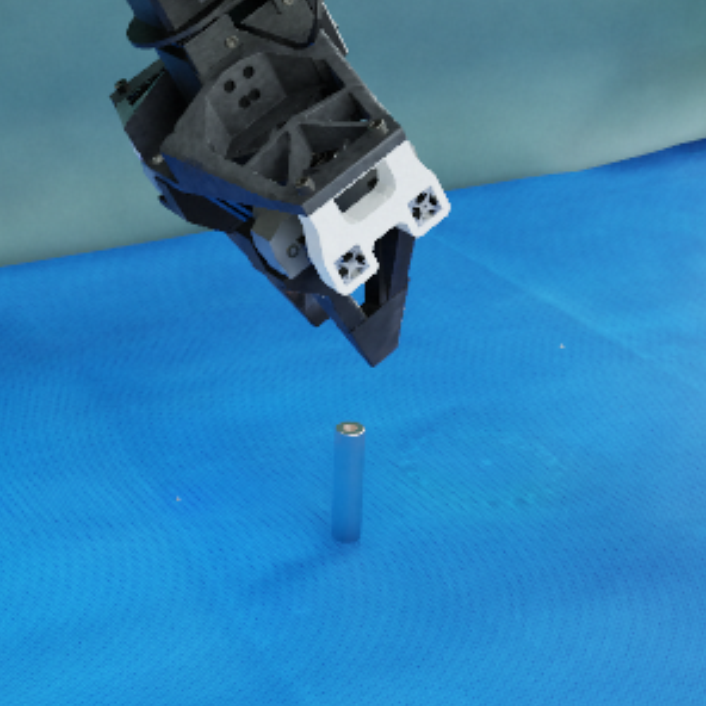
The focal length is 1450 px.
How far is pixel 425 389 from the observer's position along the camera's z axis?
72.8cm

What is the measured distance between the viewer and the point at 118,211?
2.952ft

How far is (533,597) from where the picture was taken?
1.863ft

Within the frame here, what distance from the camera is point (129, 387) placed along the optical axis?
0.72 meters

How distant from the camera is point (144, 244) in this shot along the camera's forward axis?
90.5 centimetres

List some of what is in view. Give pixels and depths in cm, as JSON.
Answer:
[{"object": "metal shaft", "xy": [349, 459], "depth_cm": 57.8}]

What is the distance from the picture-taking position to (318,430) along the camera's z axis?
0.69 metres

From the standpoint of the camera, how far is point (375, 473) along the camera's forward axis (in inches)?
25.61

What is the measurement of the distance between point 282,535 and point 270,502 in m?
0.03

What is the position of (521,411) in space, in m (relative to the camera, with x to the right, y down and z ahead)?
(0.079, 0.028, 0.710)

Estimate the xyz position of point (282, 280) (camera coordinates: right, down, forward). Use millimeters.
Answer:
(-23, -24, 474)

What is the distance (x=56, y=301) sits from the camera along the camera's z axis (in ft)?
2.69

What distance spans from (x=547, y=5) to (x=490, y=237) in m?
0.20

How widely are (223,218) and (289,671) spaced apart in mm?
167
